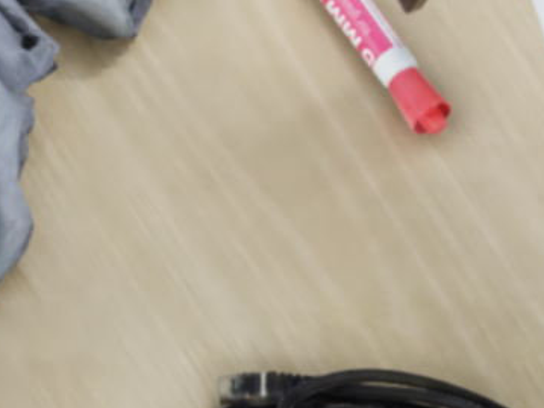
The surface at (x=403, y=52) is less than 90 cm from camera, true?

Nope

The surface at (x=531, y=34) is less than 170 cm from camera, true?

Nope

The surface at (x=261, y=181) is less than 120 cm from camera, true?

Nope

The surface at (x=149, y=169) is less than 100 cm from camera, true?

Nope

